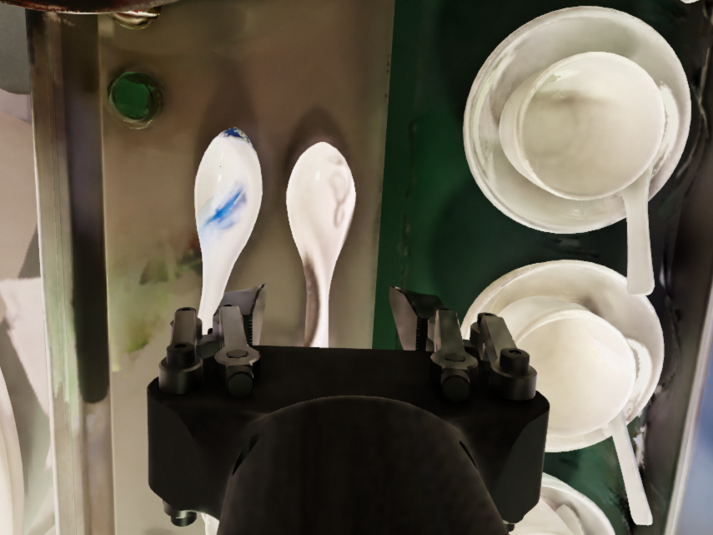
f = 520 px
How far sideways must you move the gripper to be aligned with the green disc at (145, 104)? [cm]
Left 9.4 cm.
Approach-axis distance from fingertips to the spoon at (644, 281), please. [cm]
1.4 cm.
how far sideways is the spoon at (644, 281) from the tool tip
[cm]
Right 15.2 cm.
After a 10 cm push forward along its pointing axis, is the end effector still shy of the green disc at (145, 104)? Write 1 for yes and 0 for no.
0
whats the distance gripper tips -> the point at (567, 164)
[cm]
16.5 cm.
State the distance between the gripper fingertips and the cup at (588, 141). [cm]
17.9 cm.
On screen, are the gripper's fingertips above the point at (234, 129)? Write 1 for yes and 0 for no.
0.
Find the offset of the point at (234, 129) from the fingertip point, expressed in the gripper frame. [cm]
Left 4.5 cm, up 7.3 cm and forward 3.0 cm.
